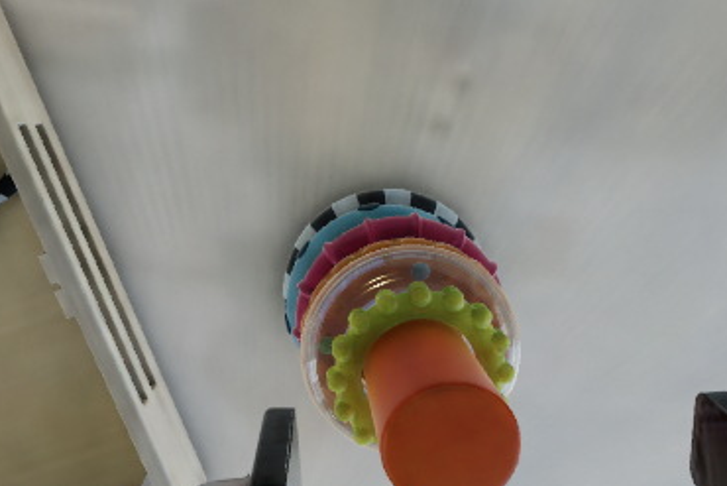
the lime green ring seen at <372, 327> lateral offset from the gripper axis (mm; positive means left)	+20
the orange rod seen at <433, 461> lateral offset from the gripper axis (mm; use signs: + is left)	+7
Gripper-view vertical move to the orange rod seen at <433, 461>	down
